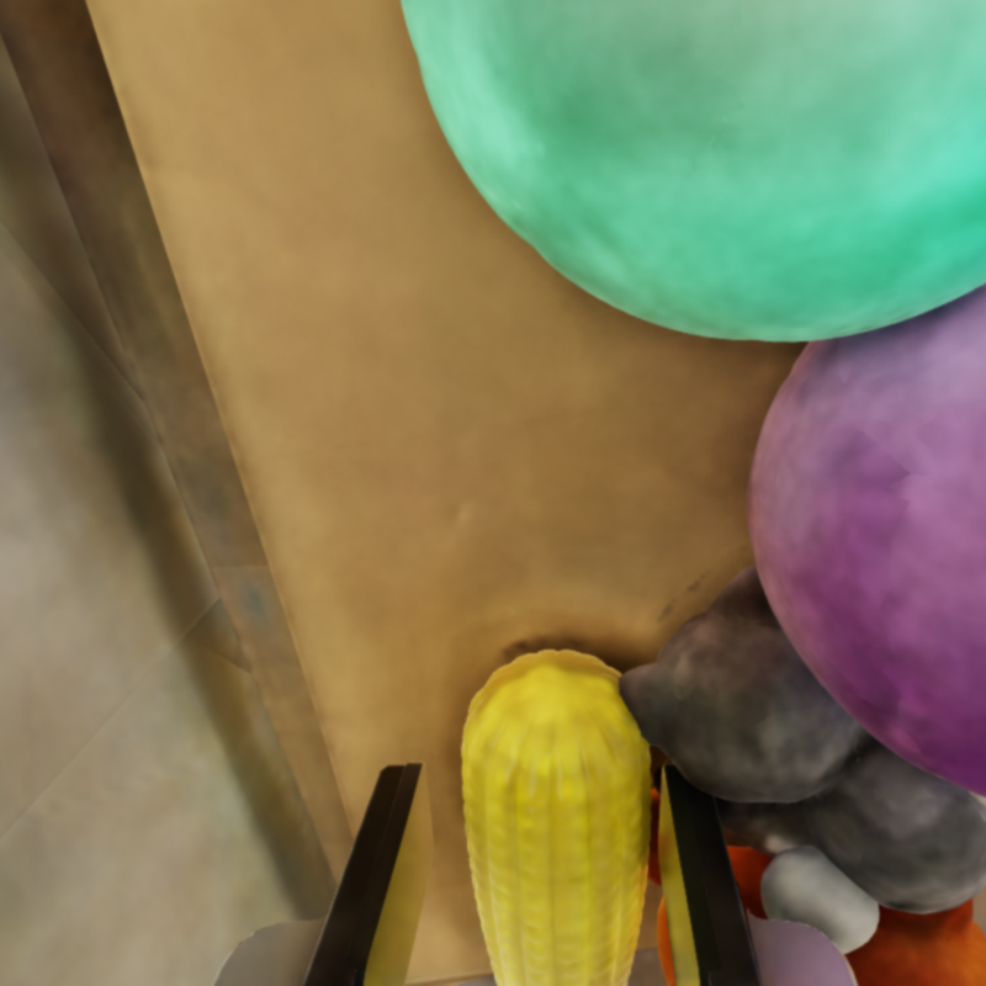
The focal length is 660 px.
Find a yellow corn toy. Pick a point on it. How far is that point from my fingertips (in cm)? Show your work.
Where the fingertips would meet: at (545, 808), depth ≈ 11.7 cm
Yellow corn toy: at (531, 798), depth ≈ 9.4 cm
Ahead = object depth - fingertip depth = 9.4 - 11.7 = -2.3 cm
Right of the fingertips ≈ -0.1 cm
Down from the fingertips ≈ -1.2 cm
Distance = √(ahead² + right² + down²) = √((-2.3)² + (-0.1)² + (-1.2)²) = 2.6 cm
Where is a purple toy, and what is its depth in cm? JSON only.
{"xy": [963, 587], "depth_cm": 6.0}
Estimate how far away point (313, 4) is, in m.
0.078
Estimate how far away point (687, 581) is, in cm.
12.0
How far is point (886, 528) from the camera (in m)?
0.063
